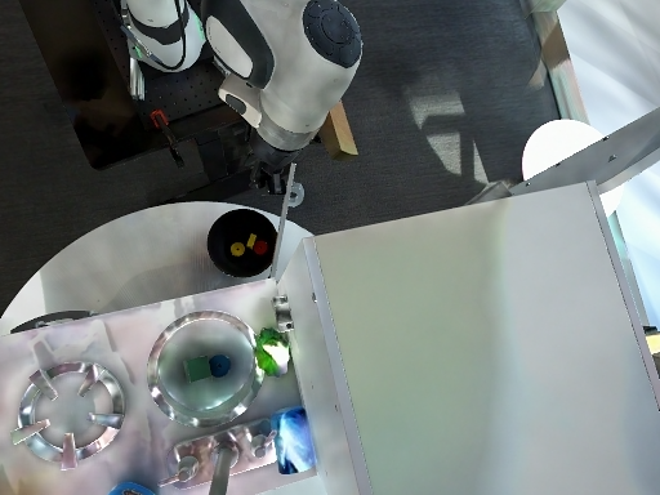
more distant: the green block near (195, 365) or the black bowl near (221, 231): the black bowl
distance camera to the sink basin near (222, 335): 70.7 cm
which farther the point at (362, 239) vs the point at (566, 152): the point at (566, 152)
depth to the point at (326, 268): 32.2 cm
